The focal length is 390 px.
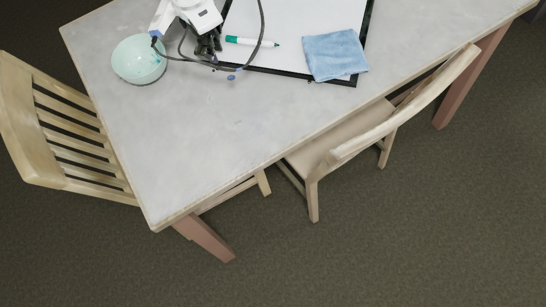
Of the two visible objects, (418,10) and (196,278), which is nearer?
(418,10)

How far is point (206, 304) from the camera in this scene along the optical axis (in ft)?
5.141

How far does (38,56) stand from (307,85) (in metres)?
1.864

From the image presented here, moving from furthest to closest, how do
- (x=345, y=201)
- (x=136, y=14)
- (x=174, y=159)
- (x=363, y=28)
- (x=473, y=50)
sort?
(x=345, y=201) > (x=136, y=14) > (x=363, y=28) > (x=174, y=159) > (x=473, y=50)

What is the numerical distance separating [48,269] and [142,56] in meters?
1.134

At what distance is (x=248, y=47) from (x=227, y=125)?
245mm

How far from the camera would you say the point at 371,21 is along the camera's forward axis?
1.108 m

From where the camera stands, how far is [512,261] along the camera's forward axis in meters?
1.513

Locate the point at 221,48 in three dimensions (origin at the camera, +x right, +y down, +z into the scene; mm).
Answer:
(-141, -286, 1065)

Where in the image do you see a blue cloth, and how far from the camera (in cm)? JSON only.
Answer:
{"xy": [318, 50], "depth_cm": 103.7}

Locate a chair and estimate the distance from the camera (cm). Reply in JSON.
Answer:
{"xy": [32, 171], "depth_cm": 86.4}

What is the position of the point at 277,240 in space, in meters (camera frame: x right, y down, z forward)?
(0.019, 0.363, 1.642)

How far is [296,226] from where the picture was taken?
1657mm

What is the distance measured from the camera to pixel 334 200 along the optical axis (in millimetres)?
1685

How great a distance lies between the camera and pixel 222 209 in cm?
172.1

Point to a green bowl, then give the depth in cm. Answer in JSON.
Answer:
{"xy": [131, 58], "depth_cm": 111.4}

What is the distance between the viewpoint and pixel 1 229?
70.64 inches

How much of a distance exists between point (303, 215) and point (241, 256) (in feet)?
1.010

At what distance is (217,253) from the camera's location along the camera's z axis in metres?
1.451

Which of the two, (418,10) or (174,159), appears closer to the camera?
(174,159)
